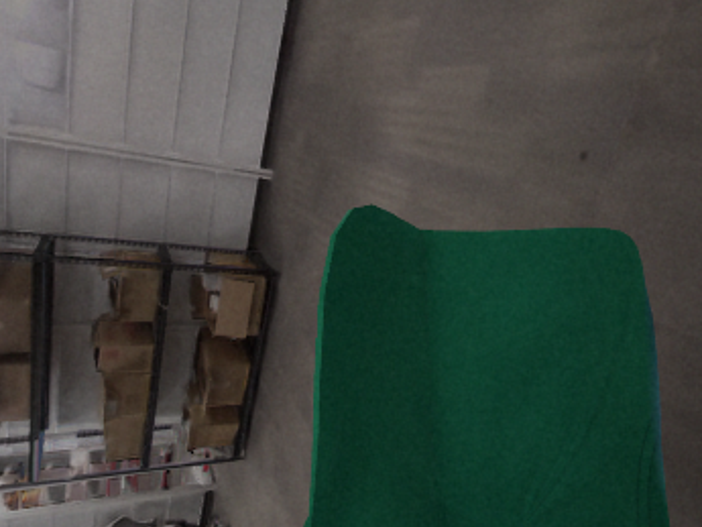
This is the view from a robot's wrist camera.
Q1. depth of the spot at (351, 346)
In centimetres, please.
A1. 14.0 cm

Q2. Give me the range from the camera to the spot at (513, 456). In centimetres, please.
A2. 23.8 cm

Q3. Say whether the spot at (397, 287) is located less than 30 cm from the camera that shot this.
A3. yes

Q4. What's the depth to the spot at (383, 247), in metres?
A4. 0.175 m

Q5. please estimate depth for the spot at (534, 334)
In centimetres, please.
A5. 26.0 cm

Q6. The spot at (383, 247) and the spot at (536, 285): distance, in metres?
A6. 0.134 m

